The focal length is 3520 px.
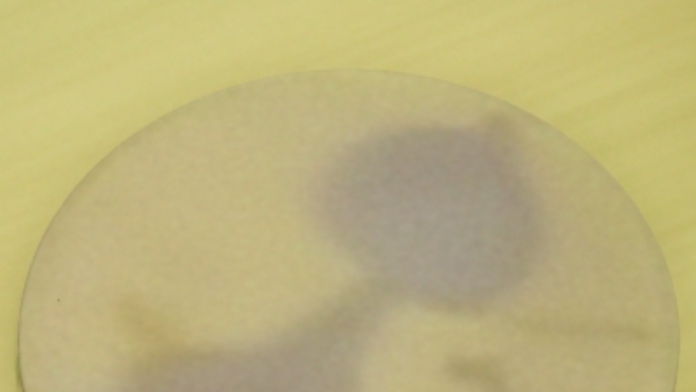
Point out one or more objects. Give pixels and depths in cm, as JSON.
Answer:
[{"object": "round coaster", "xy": [485, 291], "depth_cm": 47.7}]

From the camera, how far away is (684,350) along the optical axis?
476 mm

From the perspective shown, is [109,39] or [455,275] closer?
[455,275]

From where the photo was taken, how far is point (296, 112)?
1.626 feet

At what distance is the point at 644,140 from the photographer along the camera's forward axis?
0.498 m

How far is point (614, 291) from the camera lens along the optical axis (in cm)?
47.6

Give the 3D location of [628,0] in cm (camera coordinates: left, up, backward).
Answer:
(-4.1, 2.8, -51.4)

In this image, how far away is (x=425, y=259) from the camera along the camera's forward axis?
480 millimetres

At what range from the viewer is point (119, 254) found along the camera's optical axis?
0.480 metres

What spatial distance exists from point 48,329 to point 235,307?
0.025 metres

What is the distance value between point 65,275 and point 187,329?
0.019 m

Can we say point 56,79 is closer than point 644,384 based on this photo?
No

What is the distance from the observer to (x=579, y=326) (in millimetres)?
473

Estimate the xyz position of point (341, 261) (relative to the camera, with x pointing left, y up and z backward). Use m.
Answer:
(0.001, -0.009, -0.480)

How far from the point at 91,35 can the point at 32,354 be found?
2.36 inches

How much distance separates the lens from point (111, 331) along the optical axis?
1.551ft

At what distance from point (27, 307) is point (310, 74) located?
0.182 feet
